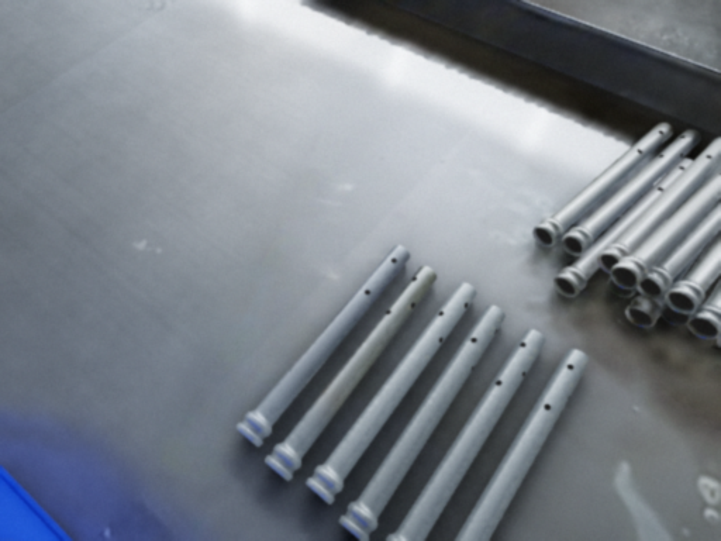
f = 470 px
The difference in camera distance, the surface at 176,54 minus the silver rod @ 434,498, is 165 mm.
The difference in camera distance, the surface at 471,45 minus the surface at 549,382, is 136 mm.
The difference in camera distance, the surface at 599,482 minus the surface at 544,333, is -35 mm.
